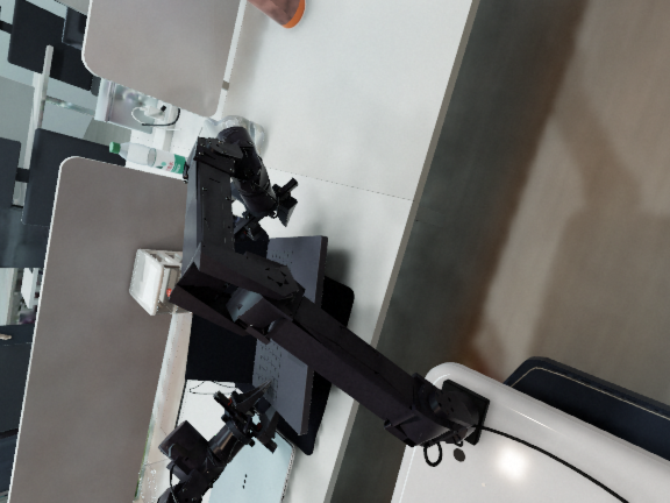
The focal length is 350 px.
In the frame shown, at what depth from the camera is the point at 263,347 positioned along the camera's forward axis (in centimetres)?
78.2

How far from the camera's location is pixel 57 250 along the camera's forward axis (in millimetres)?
856

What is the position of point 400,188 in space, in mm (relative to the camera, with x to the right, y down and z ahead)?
(119, -114, 627)

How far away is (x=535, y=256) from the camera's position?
3.721 feet

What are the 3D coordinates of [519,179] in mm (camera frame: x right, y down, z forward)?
(632, -244, 1183)

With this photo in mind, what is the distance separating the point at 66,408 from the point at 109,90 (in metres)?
1.02

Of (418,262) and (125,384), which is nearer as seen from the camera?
(125,384)

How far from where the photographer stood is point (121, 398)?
107.2cm

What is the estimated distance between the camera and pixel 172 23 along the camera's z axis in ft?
2.88

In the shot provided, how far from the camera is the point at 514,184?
1191 millimetres

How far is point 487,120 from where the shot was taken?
49.84 inches

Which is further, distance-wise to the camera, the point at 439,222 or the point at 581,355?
the point at 439,222

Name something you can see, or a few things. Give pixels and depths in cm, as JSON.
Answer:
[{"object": "water bottle", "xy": [171, 162], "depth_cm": 106.2}]

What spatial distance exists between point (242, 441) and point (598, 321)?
102.5 cm

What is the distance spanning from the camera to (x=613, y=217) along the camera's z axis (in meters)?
1.01

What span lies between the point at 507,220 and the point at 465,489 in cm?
91.7

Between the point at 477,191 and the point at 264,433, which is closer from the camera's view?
the point at 264,433

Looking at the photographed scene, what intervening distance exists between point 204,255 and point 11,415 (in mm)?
2067
